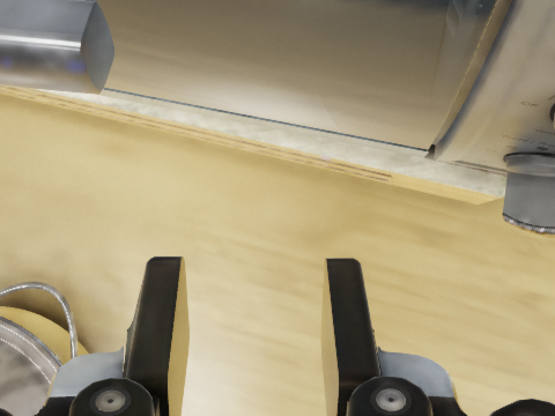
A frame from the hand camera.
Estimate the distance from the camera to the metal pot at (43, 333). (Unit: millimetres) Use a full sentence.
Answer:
The metal pot at (43, 333) is at a depth of 386 millimeters.
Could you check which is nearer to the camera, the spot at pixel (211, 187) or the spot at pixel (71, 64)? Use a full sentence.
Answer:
The nearer to the camera, of the spot at pixel (211, 187) and the spot at pixel (71, 64), is the spot at pixel (71, 64).
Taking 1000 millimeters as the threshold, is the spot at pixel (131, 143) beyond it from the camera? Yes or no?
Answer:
no
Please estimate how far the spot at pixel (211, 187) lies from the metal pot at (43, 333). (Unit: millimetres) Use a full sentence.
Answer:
A straight line from the spot at pixel (211, 187) to the metal pot at (43, 333) would be 103 millimeters long.
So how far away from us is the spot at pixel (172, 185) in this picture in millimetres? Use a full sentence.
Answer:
From where the picture was taken, the spot at pixel (172, 185) is about 420 millimeters away.
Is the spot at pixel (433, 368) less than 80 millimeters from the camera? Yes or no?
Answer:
no
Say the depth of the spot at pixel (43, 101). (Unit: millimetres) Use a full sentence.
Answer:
The image puts the spot at pixel (43, 101) at a depth of 412 millimeters.
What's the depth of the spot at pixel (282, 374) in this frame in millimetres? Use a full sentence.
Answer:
The spot at pixel (282, 374) lies at roughly 413 millimeters from the camera.
